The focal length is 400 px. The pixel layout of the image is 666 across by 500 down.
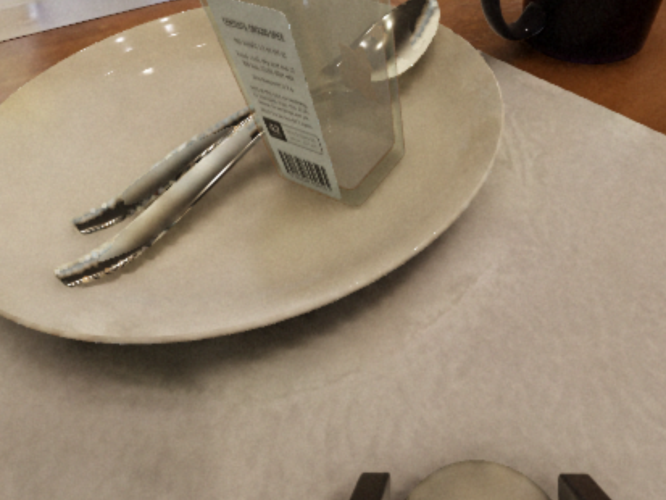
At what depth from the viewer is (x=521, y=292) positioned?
0.437 feet

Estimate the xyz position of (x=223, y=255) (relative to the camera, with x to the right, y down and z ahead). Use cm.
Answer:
(-3.6, 0.3, 16.9)

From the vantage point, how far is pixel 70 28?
0.348 meters

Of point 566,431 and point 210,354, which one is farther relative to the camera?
point 210,354

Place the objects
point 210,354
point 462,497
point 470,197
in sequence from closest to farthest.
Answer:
point 462,497, point 470,197, point 210,354

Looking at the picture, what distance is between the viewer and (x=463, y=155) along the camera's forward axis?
0.532 ft

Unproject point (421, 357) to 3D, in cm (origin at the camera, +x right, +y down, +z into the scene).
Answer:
(3.3, 3.6, 13.0)

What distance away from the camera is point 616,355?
0.363ft

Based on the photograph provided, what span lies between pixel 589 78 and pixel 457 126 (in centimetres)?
10.2

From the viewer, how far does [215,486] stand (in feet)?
0.413

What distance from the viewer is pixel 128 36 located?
25.2cm

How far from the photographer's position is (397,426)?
0.392ft

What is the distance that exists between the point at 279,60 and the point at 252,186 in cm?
7.1

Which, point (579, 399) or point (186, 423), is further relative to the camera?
point (186, 423)

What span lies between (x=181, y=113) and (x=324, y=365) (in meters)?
0.163

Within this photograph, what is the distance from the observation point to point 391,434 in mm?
119

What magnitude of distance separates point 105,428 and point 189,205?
7.8 centimetres
